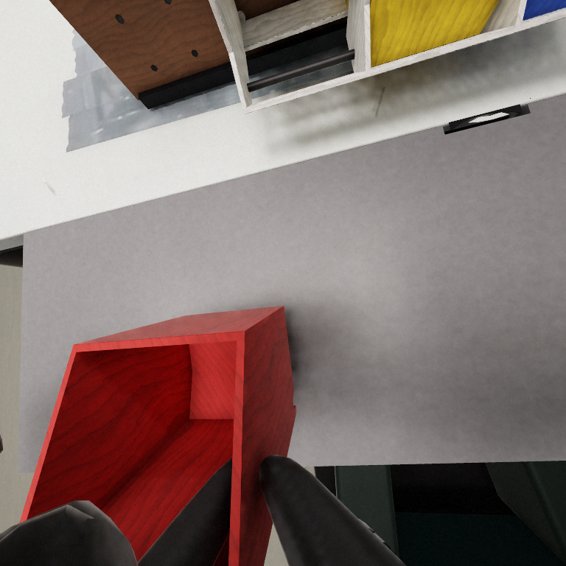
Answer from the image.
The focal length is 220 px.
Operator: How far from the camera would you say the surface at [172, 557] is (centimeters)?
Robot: 5.1 centimeters.
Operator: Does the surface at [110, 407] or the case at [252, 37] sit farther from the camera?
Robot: The case at [252, 37].
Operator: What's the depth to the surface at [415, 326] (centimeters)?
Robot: 16.1 centimeters.
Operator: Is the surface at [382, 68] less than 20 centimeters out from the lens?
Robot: Yes.
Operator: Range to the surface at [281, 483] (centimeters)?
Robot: 6.1 centimeters.
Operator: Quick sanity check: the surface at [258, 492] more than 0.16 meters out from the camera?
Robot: No.
